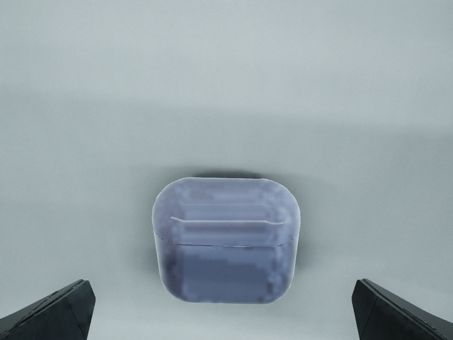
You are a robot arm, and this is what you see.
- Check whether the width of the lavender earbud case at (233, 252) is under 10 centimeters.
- yes
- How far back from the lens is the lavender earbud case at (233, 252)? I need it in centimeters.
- 13 centimeters.
